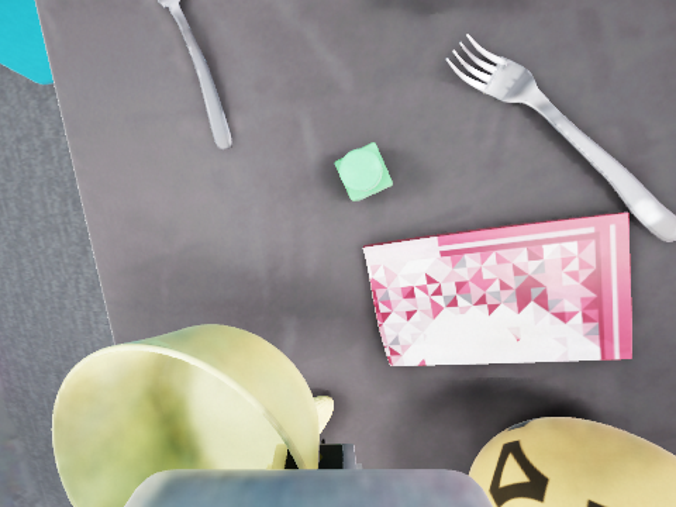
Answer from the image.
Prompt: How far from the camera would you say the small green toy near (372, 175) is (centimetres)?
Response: 18.0 cm

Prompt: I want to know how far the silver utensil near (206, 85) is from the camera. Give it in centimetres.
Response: 22.9 cm

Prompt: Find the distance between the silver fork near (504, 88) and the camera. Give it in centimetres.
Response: 19.8 cm

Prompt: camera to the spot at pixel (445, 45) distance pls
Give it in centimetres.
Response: 20.2 cm

